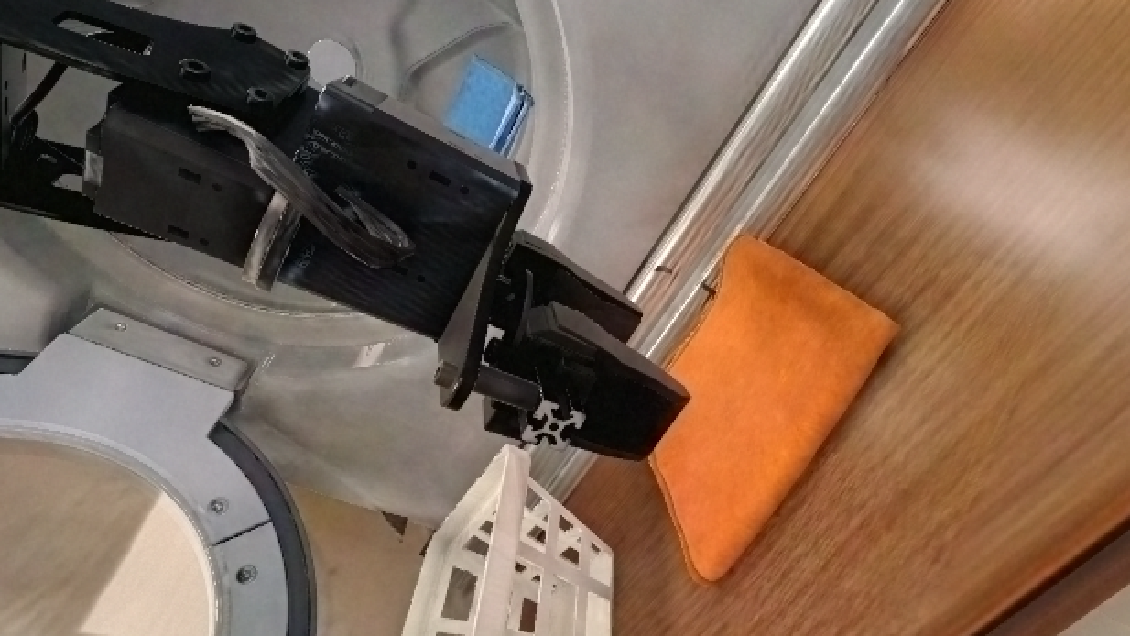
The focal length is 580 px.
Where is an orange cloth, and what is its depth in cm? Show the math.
Location: (762, 318)
Endpoints: (666, 505), (821, 275)
Size in pixels = sqrt((821 - 666)**2 + (505 - 275)**2) = 277 px
True size ~ 10.3 cm
Depth = focal length * true size / size in pixels = 580 * 10.3 / 277 = 21.6 cm
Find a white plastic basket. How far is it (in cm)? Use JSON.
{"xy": [581, 629], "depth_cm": 22.1}
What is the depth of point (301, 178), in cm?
10.1
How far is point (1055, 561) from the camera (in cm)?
11.1
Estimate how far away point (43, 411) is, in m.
0.23
